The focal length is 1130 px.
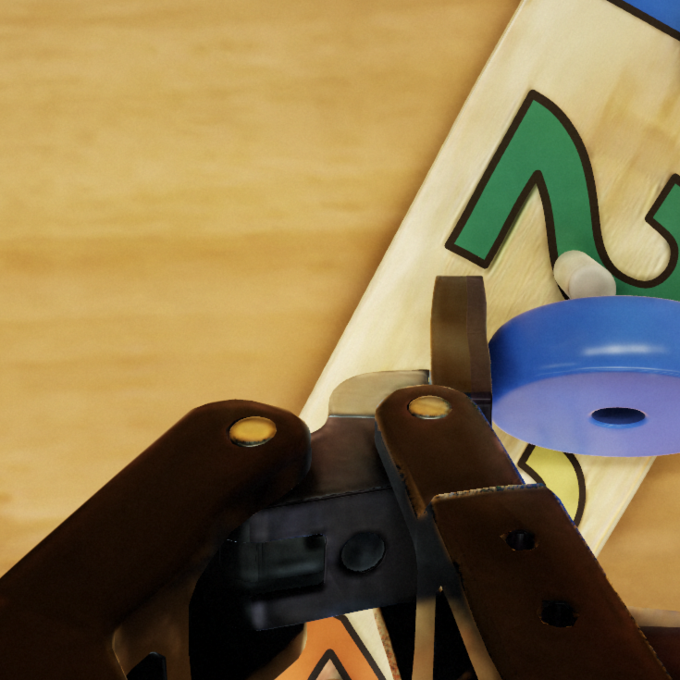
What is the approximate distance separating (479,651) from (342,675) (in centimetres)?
11.3

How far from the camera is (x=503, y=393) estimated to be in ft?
0.497

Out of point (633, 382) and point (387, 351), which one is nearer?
point (633, 382)

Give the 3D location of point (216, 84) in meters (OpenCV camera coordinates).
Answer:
(-0.020, -0.042, 0.188)

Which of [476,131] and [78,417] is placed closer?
[476,131]

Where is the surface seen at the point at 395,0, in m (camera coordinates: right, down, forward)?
(0.009, -0.056, 0.183)

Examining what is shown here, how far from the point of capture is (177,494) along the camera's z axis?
0.354 feet

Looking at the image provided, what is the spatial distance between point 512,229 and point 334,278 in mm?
33

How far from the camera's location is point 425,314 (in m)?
0.180

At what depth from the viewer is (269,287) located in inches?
7.63

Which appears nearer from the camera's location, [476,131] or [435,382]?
[435,382]

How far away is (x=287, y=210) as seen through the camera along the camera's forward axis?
0.191 m

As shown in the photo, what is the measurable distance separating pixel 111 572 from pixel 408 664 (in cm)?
3.7

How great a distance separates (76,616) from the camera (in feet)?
0.303

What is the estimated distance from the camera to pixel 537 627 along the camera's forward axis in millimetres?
84

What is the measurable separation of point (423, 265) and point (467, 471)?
0.073 meters

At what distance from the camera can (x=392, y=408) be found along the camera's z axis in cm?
12.2
